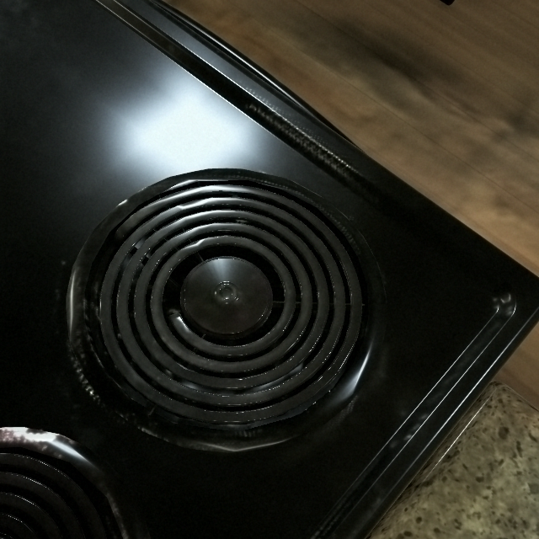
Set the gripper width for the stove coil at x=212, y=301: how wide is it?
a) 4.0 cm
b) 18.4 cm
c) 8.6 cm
b)
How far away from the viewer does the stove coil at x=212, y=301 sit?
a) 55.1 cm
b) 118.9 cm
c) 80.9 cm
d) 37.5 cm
a)
